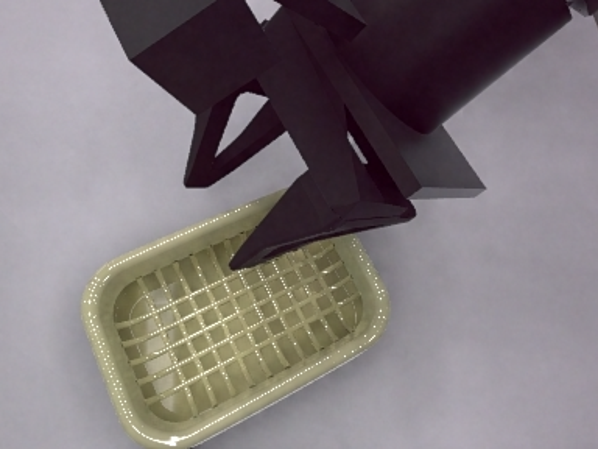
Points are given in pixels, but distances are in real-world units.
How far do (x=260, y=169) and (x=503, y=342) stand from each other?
162 millimetres

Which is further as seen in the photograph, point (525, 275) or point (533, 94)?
point (533, 94)

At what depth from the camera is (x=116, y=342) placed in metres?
0.202

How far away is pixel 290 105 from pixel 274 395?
11.6 cm

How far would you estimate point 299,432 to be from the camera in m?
0.220

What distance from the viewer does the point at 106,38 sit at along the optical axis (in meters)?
0.291

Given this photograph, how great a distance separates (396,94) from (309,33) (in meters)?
0.033

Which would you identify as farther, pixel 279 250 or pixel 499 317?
pixel 499 317

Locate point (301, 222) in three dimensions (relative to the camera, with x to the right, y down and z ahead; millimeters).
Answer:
(1, -1, 155)

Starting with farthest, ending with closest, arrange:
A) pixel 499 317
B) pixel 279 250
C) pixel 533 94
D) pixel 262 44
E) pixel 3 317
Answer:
pixel 533 94, pixel 499 317, pixel 3 317, pixel 279 250, pixel 262 44

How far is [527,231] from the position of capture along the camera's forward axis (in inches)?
10.66

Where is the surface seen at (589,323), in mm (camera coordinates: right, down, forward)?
(160, 55, 254)

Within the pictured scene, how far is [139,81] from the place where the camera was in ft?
0.924

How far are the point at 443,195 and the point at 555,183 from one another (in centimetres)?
17.8

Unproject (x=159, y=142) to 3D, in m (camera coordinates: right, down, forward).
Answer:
(-0.078, -0.046, 0.268)

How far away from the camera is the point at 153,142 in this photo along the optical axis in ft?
0.879

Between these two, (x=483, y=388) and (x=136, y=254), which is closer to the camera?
(x=136, y=254)

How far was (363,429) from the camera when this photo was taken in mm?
223

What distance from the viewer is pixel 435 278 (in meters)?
0.255

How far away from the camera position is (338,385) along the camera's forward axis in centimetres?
22.9

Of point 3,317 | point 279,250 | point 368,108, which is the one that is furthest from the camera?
point 3,317

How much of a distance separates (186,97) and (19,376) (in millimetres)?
185

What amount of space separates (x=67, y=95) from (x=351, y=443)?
0.787ft
